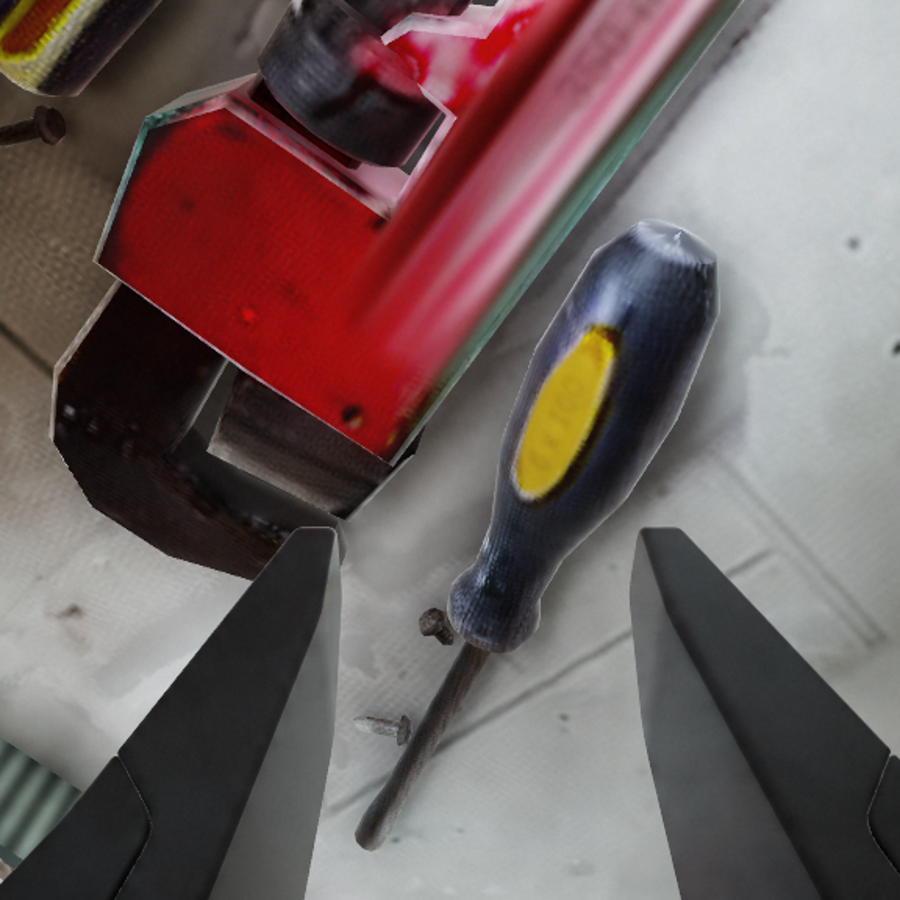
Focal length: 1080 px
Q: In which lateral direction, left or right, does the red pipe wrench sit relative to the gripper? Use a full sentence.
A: In the photo, the red pipe wrench is found to the left of the gripper.
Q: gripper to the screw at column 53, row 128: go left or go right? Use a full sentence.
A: The lateral correction needed for the screw at column 53, row 128 is to the left.
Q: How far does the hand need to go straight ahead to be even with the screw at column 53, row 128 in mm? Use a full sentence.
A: Along the gripper's pointing direction, the screw at column 53, row 128 lies ahead of the fingertips by 111 millimetres.
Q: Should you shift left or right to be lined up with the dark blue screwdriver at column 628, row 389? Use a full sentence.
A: The dark blue screwdriver at column 628, row 389 lies to the gripper's right.
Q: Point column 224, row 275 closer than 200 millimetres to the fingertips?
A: Yes.
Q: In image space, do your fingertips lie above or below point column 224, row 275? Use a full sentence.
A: The fingertips appear below point column 224, row 275 in the frame.
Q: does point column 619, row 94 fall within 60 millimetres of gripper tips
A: No.
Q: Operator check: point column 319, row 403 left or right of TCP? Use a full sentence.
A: Relative to the end effector, point column 319, row 403 falls on the left.
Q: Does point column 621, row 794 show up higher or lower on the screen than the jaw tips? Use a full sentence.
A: In the photo, point column 621, row 794 appears lower than the jaw tips.
